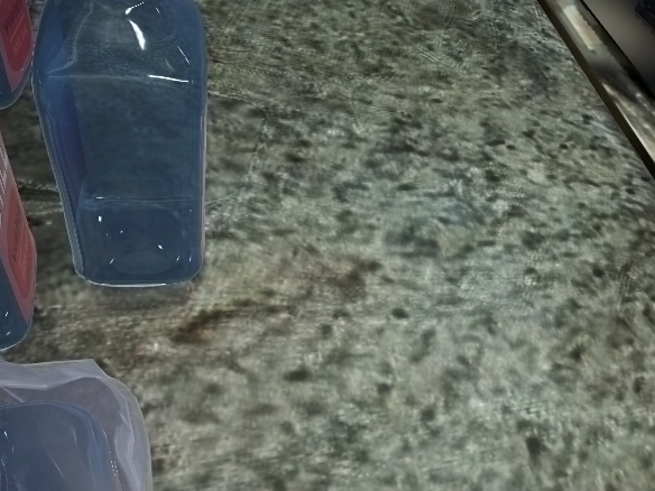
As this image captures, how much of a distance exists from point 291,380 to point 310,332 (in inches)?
1.10

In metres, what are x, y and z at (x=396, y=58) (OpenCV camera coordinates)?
(0.051, -0.139, 0.478)

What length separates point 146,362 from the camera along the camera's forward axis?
1.006 feet

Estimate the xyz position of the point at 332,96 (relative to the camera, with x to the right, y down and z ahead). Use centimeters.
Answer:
(0.4, -10.1, 44.0)

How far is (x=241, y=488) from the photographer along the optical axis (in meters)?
0.28

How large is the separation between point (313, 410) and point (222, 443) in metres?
0.04

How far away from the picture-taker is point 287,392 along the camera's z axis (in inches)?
12.13

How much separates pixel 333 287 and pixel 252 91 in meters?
0.16

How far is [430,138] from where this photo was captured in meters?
0.43

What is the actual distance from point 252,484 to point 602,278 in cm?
23.4

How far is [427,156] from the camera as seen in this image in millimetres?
420

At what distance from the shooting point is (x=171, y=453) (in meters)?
0.28

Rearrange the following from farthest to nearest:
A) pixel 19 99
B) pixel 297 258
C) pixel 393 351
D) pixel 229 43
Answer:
pixel 229 43 > pixel 19 99 > pixel 297 258 > pixel 393 351

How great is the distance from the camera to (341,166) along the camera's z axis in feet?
1.32

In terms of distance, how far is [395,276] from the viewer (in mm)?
358

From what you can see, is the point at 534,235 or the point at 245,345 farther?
the point at 534,235
